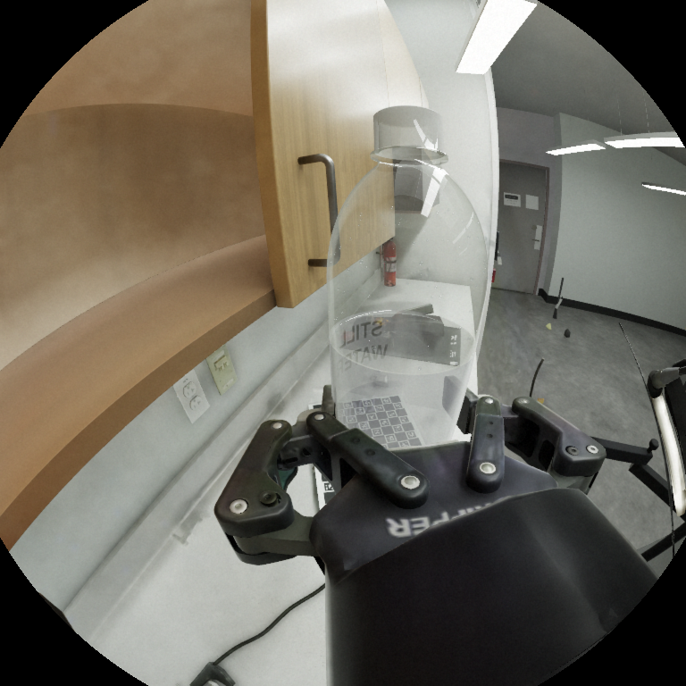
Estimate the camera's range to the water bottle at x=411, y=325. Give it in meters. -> 0.089 meters.
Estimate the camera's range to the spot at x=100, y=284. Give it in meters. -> 0.305 meters.
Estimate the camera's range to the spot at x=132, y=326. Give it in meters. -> 0.205 meters.
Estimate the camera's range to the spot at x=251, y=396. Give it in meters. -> 0.739 meters.
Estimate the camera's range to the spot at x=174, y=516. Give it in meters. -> 0.462 meters.
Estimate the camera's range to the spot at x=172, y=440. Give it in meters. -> 0.489 meters.
